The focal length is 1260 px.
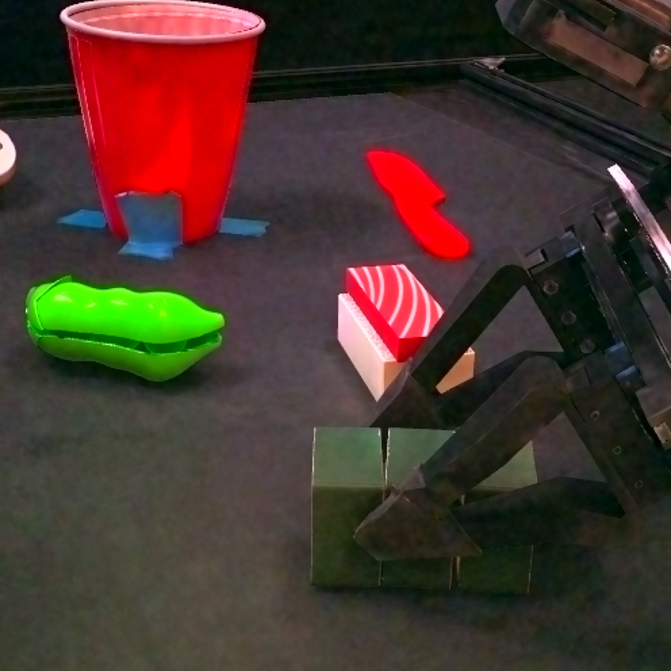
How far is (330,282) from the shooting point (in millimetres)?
615

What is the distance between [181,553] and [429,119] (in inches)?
22.67

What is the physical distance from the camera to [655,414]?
297mm

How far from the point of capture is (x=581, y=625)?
36.6 centimetres

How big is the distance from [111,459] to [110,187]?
0.764 feet

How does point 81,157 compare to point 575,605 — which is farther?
point 81,157

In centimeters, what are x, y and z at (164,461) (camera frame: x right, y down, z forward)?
(-6.1, 4.5, 45.0)

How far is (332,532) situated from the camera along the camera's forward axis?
0.37 meters

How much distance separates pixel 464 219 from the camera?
70.6 centimetres

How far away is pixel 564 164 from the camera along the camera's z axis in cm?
81.7

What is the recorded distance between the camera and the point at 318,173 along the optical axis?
783 mm

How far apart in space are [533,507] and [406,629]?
0.181ft

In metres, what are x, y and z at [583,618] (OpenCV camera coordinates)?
(0.073, 0.084, 0.369)

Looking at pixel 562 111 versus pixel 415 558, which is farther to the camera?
pixel 562 111

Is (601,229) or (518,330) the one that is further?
(518,330)

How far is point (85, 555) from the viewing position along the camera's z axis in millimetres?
395

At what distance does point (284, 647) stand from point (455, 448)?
0.08m
